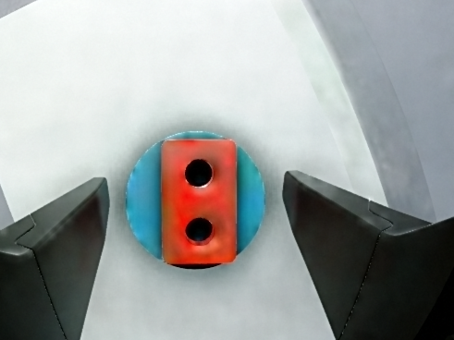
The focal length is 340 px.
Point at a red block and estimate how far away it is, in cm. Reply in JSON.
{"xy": [224, 200], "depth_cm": 11.6}
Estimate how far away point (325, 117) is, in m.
0.140
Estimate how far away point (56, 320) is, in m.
0.065
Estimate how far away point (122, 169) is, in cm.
13.7
